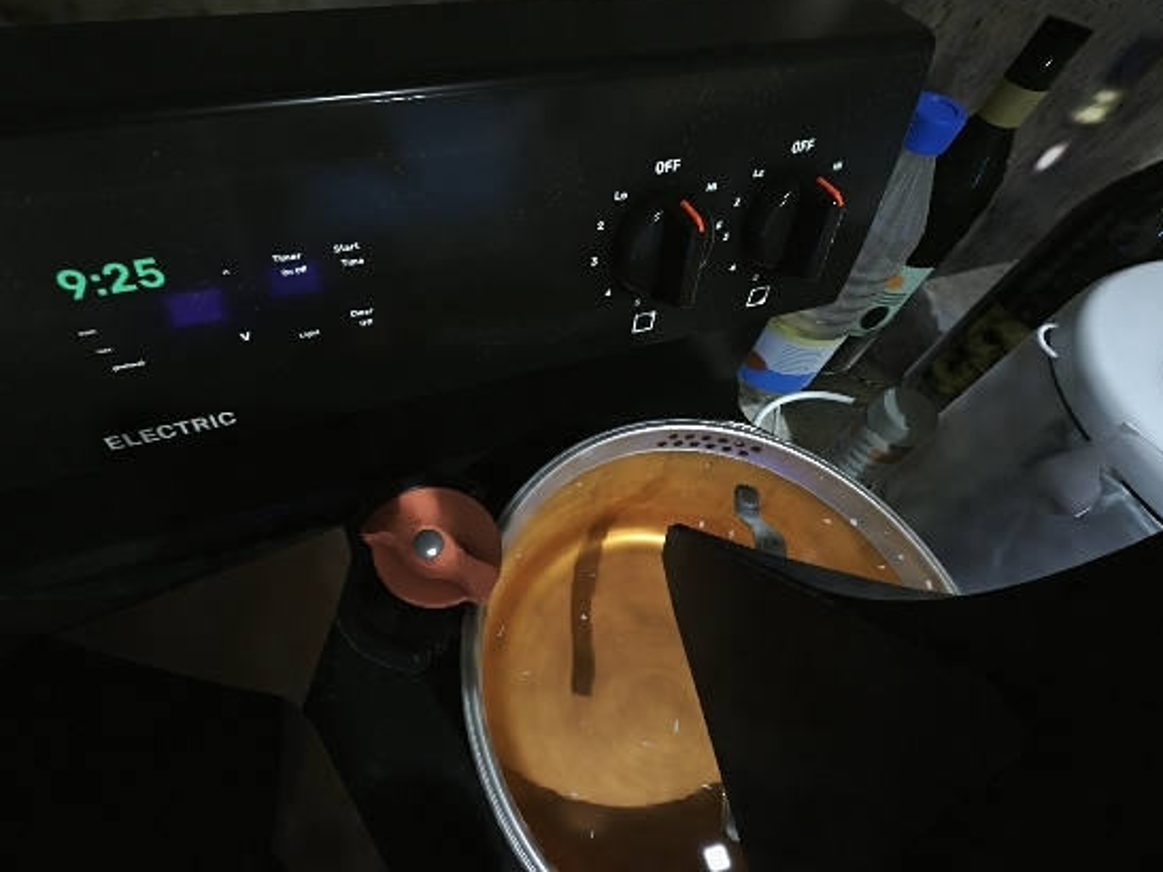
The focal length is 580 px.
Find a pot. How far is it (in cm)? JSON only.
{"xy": [443, 558], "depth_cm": 23.4}
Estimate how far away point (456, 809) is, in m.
0.330
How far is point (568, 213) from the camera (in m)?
0.258
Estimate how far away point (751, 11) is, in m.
0.269
